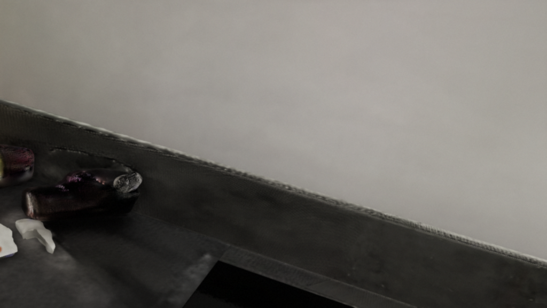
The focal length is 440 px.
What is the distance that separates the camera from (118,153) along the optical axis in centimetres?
57.8

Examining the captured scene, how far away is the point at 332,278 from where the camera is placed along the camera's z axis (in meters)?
0.55

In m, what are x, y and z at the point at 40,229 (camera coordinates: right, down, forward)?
(-0.270, 0.087, 0.507)

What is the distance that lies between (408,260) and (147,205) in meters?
0.34

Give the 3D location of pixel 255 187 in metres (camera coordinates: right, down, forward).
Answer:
(-0.023, 0.041, 0.538)

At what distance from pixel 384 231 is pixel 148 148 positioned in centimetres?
31.2

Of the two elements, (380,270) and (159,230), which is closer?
(380,270)

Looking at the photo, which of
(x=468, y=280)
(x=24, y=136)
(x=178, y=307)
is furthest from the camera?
(x=24, y=136)

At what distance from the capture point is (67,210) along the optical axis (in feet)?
1.76

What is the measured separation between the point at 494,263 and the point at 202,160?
1.189ft

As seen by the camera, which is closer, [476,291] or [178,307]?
[178,307]

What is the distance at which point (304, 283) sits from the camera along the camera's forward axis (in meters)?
0.53

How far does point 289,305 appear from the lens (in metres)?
0.48

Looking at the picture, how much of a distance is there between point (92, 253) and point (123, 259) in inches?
1.44

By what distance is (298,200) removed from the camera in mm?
527

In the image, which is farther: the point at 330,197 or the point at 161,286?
the point at 330,197

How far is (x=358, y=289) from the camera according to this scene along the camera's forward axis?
54.0 cm

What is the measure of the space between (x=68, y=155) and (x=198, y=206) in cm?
20.0

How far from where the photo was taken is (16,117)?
0.61 meters

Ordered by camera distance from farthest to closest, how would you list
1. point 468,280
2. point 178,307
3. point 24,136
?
1. point 24,136
2. point 468,280
3. point 178,307

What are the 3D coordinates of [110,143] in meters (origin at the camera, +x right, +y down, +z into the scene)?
(-0.215, -0.014, 0.577)

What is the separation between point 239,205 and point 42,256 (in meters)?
0.23

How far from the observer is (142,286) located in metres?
0.47
